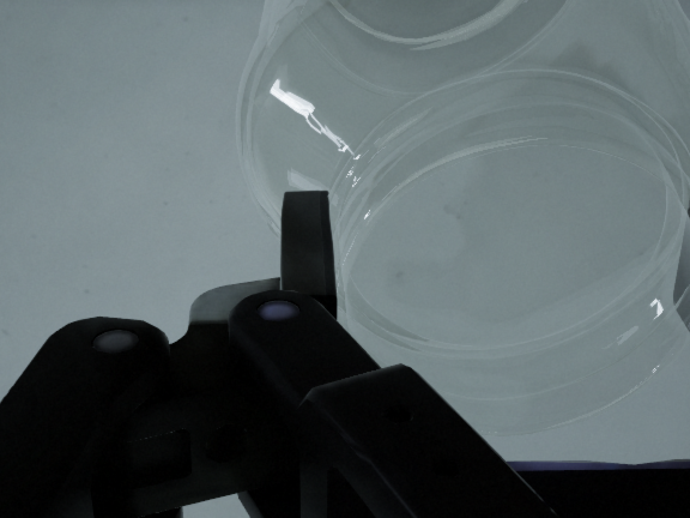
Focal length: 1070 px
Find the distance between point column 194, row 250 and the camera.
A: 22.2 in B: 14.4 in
B: 14.4 in
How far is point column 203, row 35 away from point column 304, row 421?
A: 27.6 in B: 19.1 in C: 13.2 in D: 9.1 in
D: 9.1 in
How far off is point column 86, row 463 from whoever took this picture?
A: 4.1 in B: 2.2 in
A: 4.1 in
